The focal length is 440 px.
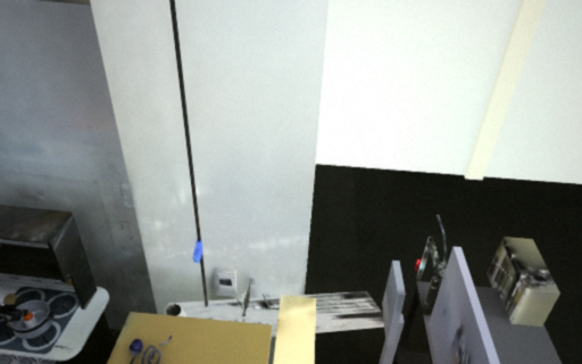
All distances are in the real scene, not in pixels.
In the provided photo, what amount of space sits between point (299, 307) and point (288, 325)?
6.1 cm

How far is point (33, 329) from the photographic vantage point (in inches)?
57.13

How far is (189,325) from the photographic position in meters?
0.985

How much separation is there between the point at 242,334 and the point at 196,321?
113mm

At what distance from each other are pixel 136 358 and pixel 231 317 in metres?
0.448

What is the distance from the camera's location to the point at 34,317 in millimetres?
1504

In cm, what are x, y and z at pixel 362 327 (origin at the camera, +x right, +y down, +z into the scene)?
(21.7, 44.3, 133.8)

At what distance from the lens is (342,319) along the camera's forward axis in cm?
135.7

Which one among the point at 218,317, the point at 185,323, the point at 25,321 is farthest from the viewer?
the point at 25,321

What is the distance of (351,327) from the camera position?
133.5 centimetres

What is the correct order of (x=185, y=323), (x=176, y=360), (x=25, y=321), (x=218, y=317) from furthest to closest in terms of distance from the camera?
1. (x=25, y=321)
2. (x=218, y=317)
3. (x=185, y=323)
4. (x=176, y=360)

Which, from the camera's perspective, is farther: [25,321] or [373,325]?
[25,321]

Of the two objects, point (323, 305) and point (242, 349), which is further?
point (323, 305)

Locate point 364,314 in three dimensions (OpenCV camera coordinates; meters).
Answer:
(0.231, 0.417, 1.375)

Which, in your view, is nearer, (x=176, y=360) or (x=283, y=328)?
(x=176, y=360)

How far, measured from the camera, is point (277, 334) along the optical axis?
40.54 inches

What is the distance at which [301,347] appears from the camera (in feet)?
3.303

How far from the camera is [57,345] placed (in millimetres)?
1457

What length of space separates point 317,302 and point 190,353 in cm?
56.1

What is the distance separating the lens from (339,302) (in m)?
1.409

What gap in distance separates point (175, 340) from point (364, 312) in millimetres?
650

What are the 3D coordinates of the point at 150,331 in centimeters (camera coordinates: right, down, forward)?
(-31.1, 33.1, 96.8)
